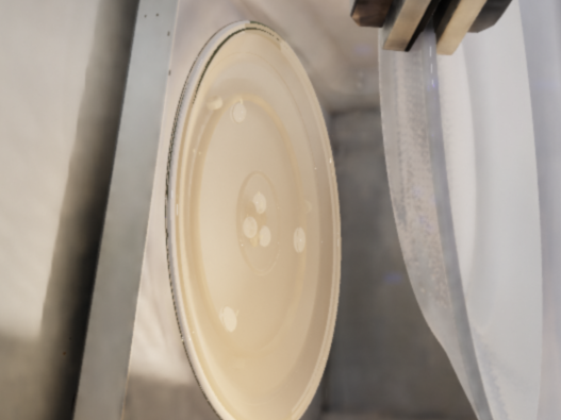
Operator: Please determine how far apart the microwave turntable at pixel (236, 161) and the plate at pixel (483, 97) are.
A) 409 millimetres B) 125 millimetres C) 738 millimetres D) 226 millimetres
Robot: D)
Operator: From the camera, how far is the plate at pixel (483, 97)?
A) 296 millimetres B) 168 millimetres
Robot: A)
Operator: Which is farther from the spot the photo was taken from, the spot at pixel (496, 236) or the spot at pixel (367, 338)?
A) the spot at pixel (496, 236) B) the spot at pixel (367, 338)
Robot: B)
Operator: Tell me how far into the scene the spot at pixel (526, 199) sits, measured from the camera.
A) 151 millimetres B) 74 millimetres C) 310 millimetres
Robot: C)
Operator: The microwave turntable at pixel (236, 161) further away than the spot at pixel (78, 177)?
A) No B) Yes
Robot: B)
